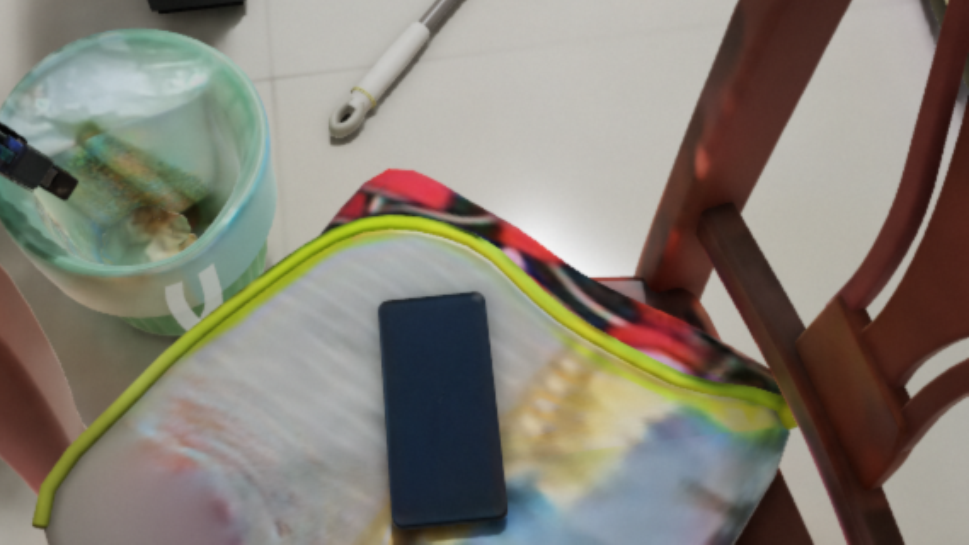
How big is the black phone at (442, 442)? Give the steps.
Real size ≈ 15.4 cm
Edges: (428, 296), (451, 525)
Apparent size = √((451 - 428)² + (525 - 296)²) = 230 px
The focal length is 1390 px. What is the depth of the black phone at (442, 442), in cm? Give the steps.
Depth = focal length · real size / apparent size = 1390 · 15.4 / 230 = 93.1 cm
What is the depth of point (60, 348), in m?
1.427
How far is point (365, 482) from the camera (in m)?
0.873
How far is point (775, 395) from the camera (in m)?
0.874
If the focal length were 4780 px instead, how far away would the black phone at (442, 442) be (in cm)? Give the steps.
Depth = focal length · real size / apparent size = 4780 · 15.4 / 230 = 320.1 cm
